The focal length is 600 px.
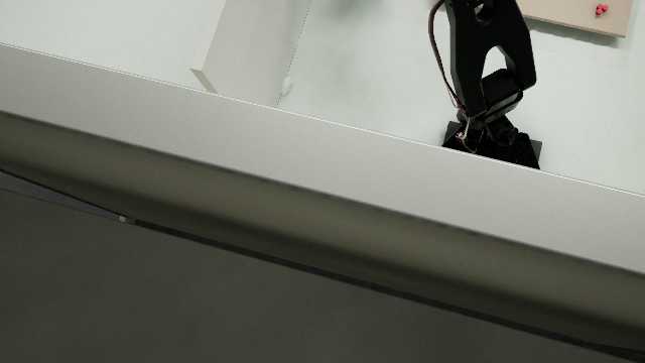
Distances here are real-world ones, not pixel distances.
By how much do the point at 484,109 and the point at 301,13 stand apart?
0.855 feet

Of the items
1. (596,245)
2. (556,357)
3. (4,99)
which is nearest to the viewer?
(596,245)

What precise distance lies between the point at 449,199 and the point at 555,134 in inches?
15.68

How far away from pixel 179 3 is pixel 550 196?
55.8cm

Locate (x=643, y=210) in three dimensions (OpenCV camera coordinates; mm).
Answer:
(161, 14, 301)

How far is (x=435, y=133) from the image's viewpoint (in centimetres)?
66.7

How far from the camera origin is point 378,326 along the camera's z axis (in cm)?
62.9

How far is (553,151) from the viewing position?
652mm

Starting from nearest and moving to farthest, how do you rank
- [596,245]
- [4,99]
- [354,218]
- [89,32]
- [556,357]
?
[596,245] < [4,99] < [354,218] < [556,357] < [89,32]

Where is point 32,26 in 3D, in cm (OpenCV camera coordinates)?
(-35.6, -19.0, 73.8)

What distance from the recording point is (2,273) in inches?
26.60

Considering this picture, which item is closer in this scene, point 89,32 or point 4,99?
point 4,99

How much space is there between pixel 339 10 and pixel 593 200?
0.471 metres

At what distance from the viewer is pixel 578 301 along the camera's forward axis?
526 mm

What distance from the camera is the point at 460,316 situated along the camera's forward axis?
624 millimetres

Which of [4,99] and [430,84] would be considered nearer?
[4,99]

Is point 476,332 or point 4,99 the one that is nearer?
point 4,99

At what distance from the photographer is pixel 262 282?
2.129 feet

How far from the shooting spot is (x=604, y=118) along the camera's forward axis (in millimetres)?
655

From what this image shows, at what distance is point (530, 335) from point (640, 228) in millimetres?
347

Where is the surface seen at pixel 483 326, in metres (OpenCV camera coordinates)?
(0.166, 0.150, 0.620)

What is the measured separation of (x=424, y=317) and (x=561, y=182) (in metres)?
0.350

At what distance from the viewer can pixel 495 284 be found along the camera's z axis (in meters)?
0.582
